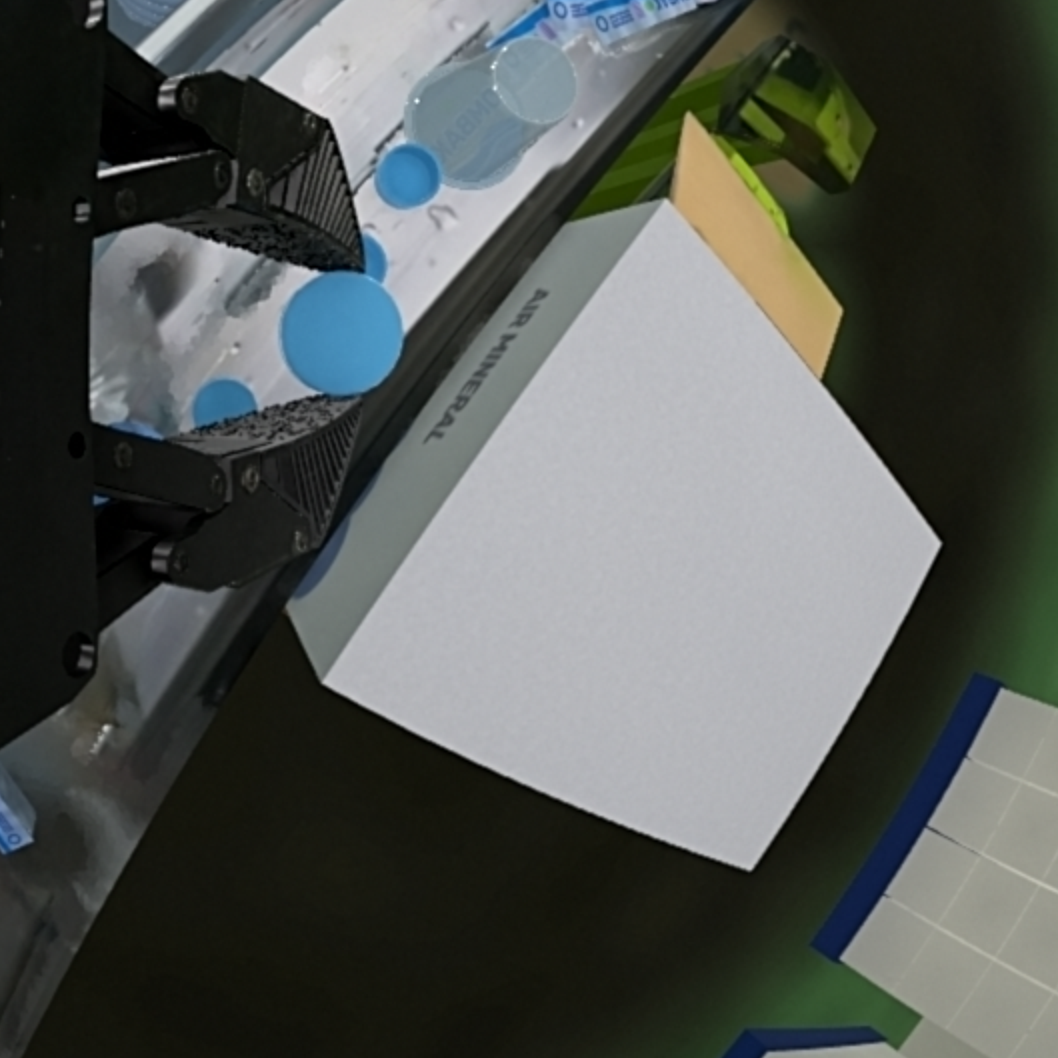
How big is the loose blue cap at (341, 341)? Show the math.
Actual size ≈ 3.2 cm
Edge pixels: (341, 270), (341, 395)
Size in the image = 395 - 270 = 125 px
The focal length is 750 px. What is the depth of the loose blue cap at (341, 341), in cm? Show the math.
Distance from the camera = focal length × actual size / size in the image = 750 × 3.2 / 125 = 19.2 cm
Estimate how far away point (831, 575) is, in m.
0.417
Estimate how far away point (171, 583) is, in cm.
10.2
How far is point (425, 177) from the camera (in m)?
0.376
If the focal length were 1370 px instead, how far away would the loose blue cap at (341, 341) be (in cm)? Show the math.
Distance from the camera = focal length × actual size / size in the image = 1370 × 3.2 / 125 = 35.1 cm
